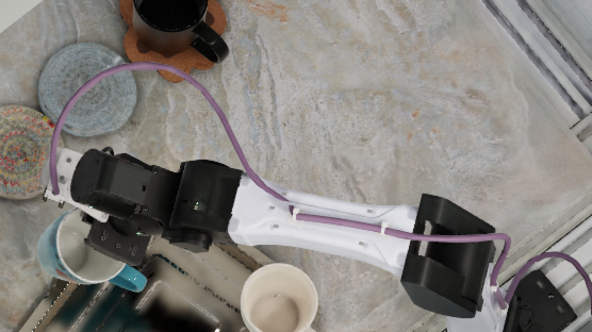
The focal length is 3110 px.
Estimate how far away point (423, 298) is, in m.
3.014
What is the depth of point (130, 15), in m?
3.466
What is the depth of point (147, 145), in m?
3.447
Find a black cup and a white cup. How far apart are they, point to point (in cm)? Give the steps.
Black cup: at (149, 25), depth ≈ 336.4 cm
White cup: at (291, 315), depth ≈ 340.5 cm
Difference in the image plane ≈ 35.0 cm
Depth difference = 340.5 - 336.4 = 4.1 cm
Total distance = √(difference in the image plane² + depth difference²) = √(35.0² + 4.1²) = 35.2 cm
